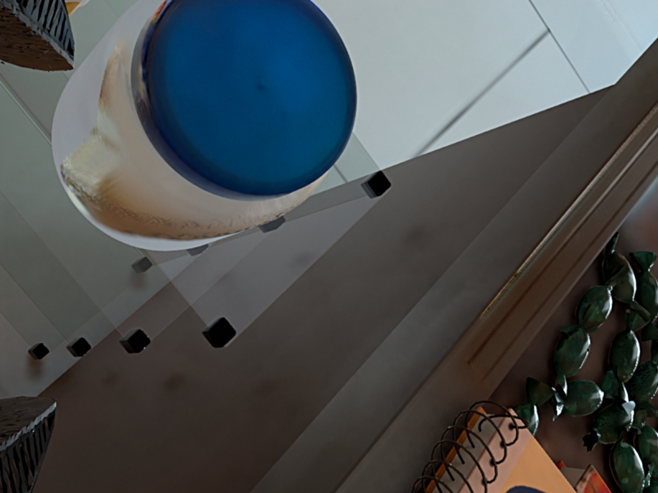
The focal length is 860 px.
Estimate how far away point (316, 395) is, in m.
0.48
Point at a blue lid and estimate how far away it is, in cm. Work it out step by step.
Position in the image: (209, 111)
Edges: (160, 3), (327, 170)
Size in pixels = √((327 - 160)² + (170 - 3)²) = 236 px
Actual size ≈ 11.8 cm
Depth = focal length × actual size / size in pixels = 860 × 11.8 / 236 = 43.0 cm
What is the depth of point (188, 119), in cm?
41.6
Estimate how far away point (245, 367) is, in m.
0.61
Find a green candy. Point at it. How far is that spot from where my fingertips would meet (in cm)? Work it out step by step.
Where the fingertips would meet: at (62, 233), depth ≈ 19.6 cm
Green candy: at (565, 348), depth ≈ 41.3 cm
Forward = object depth - fingertip depth = 41.3 - 19.6 = 21.7 cm
Right of the fingertips ≈ 16.5 cm
Down from the fingertips ≈ 6.2 cm
Total distance = √(forward² + right² + down²) = √(21.7² + 16.5² + 6.2²) = 28.0 cm
